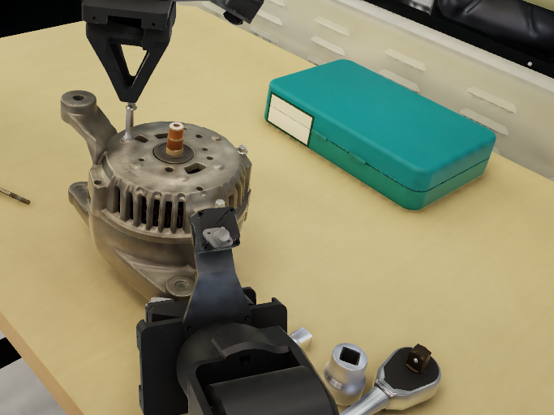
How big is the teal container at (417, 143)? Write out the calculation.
Real span ≈ 26.9 cm
Opposite edges: (271, 80), (471, 180)
Span in pixels = √((471 − 271)² + (180 − 80)²) = 224 px
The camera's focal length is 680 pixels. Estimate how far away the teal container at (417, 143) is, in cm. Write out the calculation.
Distance = focal length × real span / span in pixels = 680 × 26.9 / 224 = 81.7 cm
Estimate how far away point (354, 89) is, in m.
0.880
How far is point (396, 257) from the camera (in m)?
0.684
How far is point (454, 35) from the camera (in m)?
1.198
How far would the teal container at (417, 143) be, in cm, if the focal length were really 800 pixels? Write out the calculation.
Distance = focal length × real span / span in pixels = 800 × 26.9 / 224 = 96.1 cm
